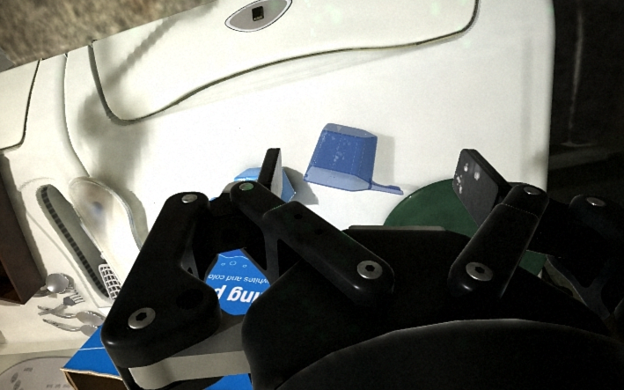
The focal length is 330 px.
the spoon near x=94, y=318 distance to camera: 29 in
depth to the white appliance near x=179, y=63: 19 in
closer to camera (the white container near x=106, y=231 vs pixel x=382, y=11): pixel x=382, y=11
